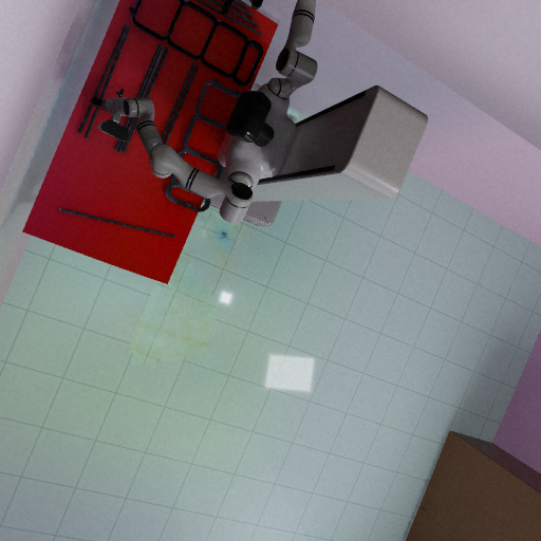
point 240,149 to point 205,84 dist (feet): 1.6
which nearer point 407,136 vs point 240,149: point 407,136
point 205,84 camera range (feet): 5.8
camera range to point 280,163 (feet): 4.9
